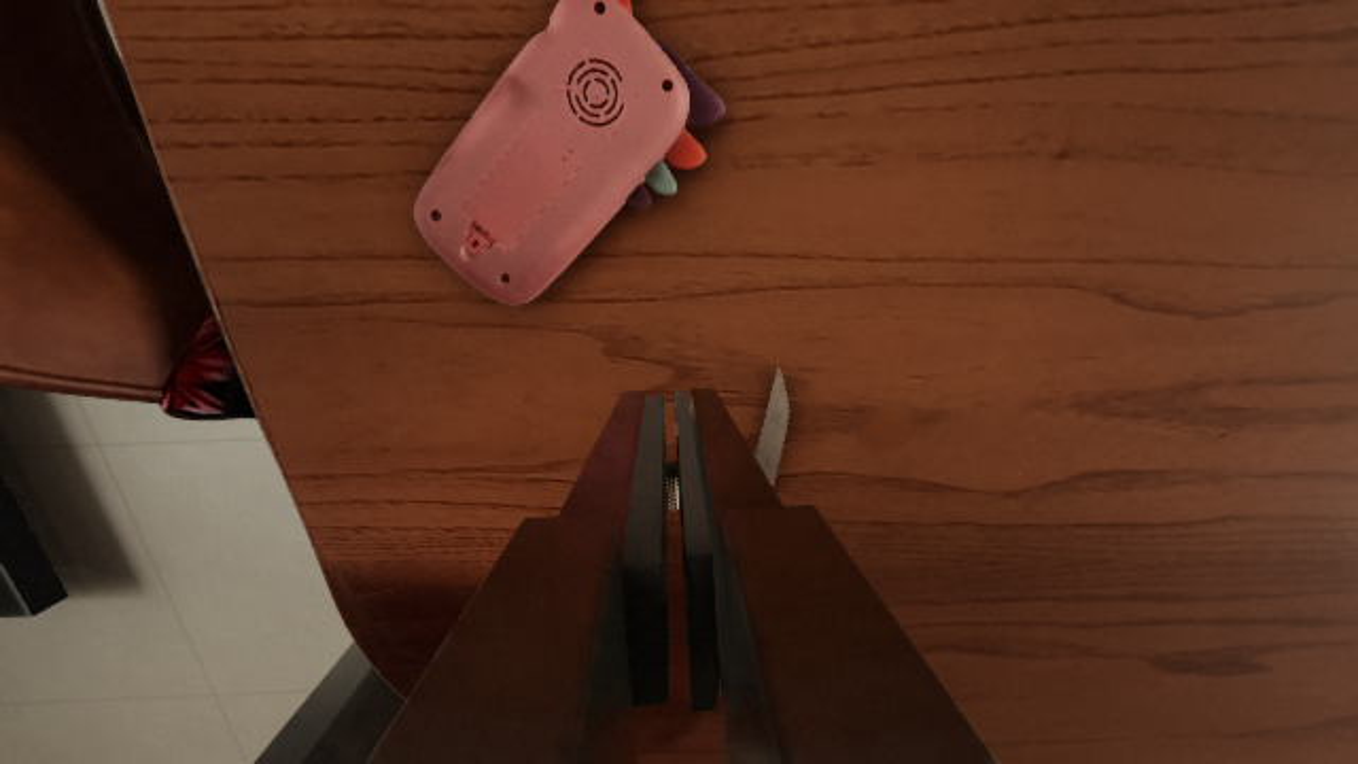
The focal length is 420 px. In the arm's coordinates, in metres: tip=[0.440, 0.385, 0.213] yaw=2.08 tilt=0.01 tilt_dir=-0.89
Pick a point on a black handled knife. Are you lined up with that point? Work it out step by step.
Black handled knife: pixel (773, 421)
Going straight down, the gripper lands at: (670, 315)
Gap right in the image ≈ 0.055 m
Gap up in the image ≈ -0.061 m
Image right, in the arm's axes = (cos(yaw), sin(yaw)) = (cos(2.08), sin(2.08)) = (-0.487, 0.873)
Image up, in the arm's axes = (-sin(yaw), cos(yaw)) = (-0.873, -0.487)
Move = gap right × image right + gap up × image up = 0.055 × (-0.487, 0.873) + (-0.061) × (-0.873, -0.487) = (0.026, 0.078) m
Target = tip + move = (0.440, 0.385) + (0.026, 0.078) = (0.466, 0.463) m
Length of the move = √(0.026² + 0.078²) = 0.082 m
Lined up (within 0.02 m)? 0.082 ≥ 0.02, so no
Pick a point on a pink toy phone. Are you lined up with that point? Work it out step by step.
Pink toy phone: pixel (656, 94)
Going straight down, the gripper lands at: (670, 315)
Gap right in the image ≈ -0.001 m
Gap up in the image ≈ 0.092 m
Image right, in the arm's axes = (cos(yaw), sin(yaw)) = (cos(2.08), sin(2.08)) = (-0.487, 0.873)
Image up, in the arm's axes = (-sin(yaw), cos(yaw)) = (-0.873, -0.487)
Move = gap right × image right + gap up × image up = -0.001 × (-0.487, 0.873) + 0.092 × (-0.873, -0.487) = (-0.080, -0.046) m
Target = tip + move = (0.440, 0.385) + (-0.080, -0.046) = (0.360, 0.339) m
Length of the move = √((-0.080)² + (-0.046)²) = 0.092 m
Lined up (within 0.02 m)? 0.092 ≥ 0.02, so no
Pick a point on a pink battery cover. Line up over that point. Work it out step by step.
Pink battery cover: pixel (531, 172)
Going straight down, the gripper lands at: (670, 315)
Gap right in the image ≈ -0.056 m
Gap up in the image ≈ 0.064 m
Image right, in the arm's axes = (cos(yaw), sin(yaw)) = (cos(2.08), sin(2.08)) = (-0.487, 0.873)
Image up, in the arm's axes = (-sin(yaw), cos(yaw)) = (-0.873, -0.487)
Move = gap right × image right + gap up × image up = -0.056 × (-0.487, 0.873) + 0.064 × (-0.873, -0.487) = (-0.029, -0.080) m
Target = tip + move = (0.440, 0.385) + (-0.029, -0.080) = (0.411, 0.305) m
Length of the move = √((-0.029)² + (-0.080)²) = 0.085 m
Lined up to begin with (within 0.02 m)? 0.085 ≥ 0.02, so no
